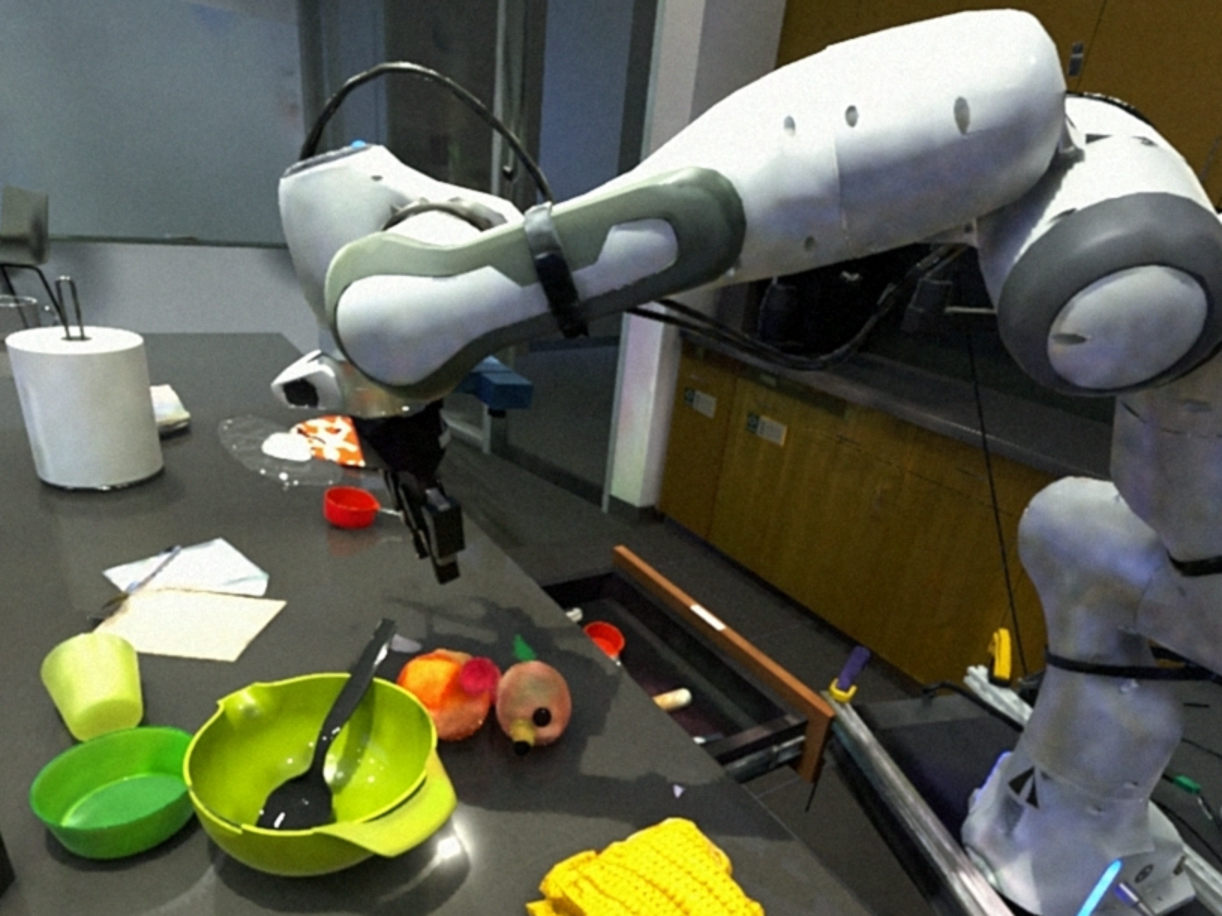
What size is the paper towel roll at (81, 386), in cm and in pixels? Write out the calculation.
Actual size: about 25.2 cm
Endpoints: (72, 326), (98, 487)
Size in the image = sqrt((98 - 72)^2 + (487 - 326)^2) = 163 px
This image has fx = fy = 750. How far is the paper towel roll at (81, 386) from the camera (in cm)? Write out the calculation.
Distance from the camera = focal length * actual size / size in the image = 750 * 25.2 / 163 = 116.0 cm
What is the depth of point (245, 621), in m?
0.903
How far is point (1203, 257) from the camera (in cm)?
34.9
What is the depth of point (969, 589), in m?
2.259
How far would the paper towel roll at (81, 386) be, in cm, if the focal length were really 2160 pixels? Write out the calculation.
Distance from the camera = focal length * actual size / size in the image = 2160 * 25.2 / 163 = 333.9 cm
